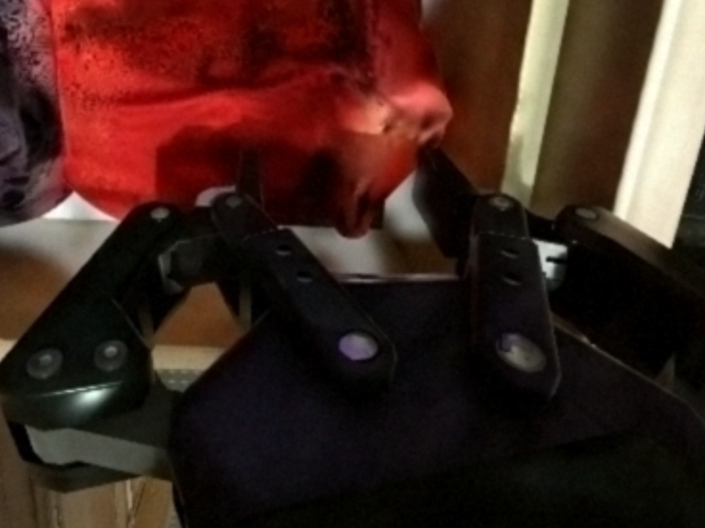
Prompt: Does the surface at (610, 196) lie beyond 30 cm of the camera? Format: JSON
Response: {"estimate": false}

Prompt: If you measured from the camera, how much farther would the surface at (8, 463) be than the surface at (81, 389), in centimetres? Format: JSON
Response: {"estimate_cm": 35.0}

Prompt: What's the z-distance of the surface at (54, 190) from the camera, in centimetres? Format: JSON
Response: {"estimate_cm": 21.1}

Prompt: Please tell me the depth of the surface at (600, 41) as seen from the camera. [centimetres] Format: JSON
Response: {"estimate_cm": 14.3}

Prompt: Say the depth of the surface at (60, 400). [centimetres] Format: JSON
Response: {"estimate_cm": 6.5}

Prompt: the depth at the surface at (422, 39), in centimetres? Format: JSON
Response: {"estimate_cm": 20.2}

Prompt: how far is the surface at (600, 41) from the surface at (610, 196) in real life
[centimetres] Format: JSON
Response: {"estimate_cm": 4.6}

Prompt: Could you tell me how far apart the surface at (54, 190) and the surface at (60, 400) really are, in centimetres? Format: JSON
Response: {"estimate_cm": 19.5}

